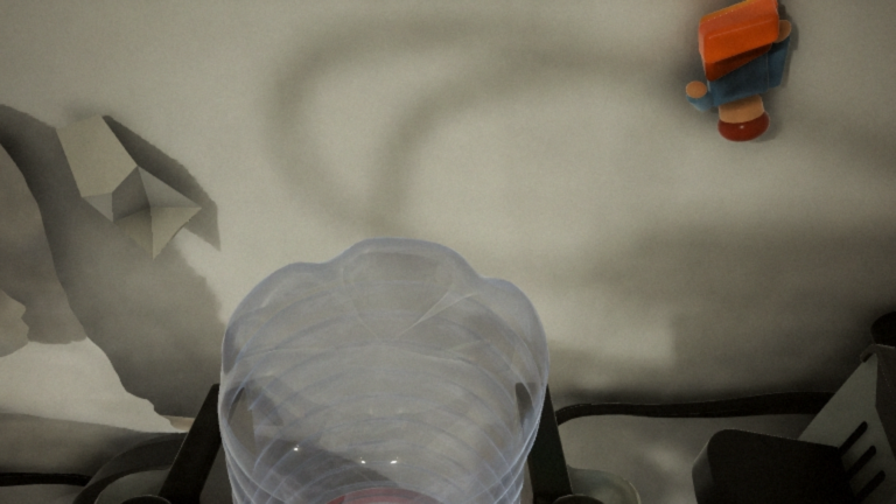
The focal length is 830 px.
Is the kettle power cord near 35,477 found on the right side of the jaws from the camera's view? Write 1 for yes and 0 for no.
0

Is the small toy figurine found on the right side of the jaws from the camera's view? Write 1 for yes and 0 for no.
1

Is the black power cord near 821,398 found on the right side of the jaws from the camera's view? Write 1 for yes and 0 for no.
1

As viewed from the wrist camera, by how much is the small toy figurine above or below the gripper's line?
up: 7.5 centimetres

How far does the arm still need to advance before the fingertips are even with the kettle power cord near 35,477?
around 12.2 centimetres

How far to go forward till I'm level with the small toy figurine?
around 2.8 centimetres

